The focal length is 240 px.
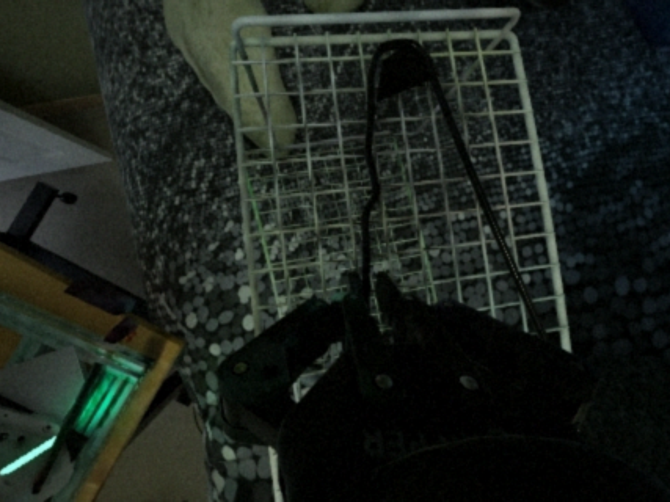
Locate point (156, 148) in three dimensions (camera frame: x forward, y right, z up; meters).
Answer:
(0.517, -0.398, 0.228)

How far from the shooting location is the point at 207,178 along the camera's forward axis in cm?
51.7

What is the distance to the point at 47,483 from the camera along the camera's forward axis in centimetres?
42.3

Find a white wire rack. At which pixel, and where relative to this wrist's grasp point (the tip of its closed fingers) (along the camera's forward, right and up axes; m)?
(314, 41), offset (0.022, -0.039, 0.195)

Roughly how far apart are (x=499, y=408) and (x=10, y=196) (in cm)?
206.5

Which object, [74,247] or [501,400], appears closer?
[501,400]

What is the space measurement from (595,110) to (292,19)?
0.804 metres

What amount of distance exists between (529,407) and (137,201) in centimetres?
72.5

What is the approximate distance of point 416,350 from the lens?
91 mm

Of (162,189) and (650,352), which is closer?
(162,189)

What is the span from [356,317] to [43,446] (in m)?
0.718

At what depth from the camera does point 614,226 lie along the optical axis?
595 millimetres

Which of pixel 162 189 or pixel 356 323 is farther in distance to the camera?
pixel 162 189

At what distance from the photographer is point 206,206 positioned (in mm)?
517

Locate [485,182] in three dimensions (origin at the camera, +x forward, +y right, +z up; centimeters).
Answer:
(57.1, 35.7, 16.4)

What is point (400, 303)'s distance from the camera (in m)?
0.120

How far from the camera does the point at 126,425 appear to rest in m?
0.512

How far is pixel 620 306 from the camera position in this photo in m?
0.596
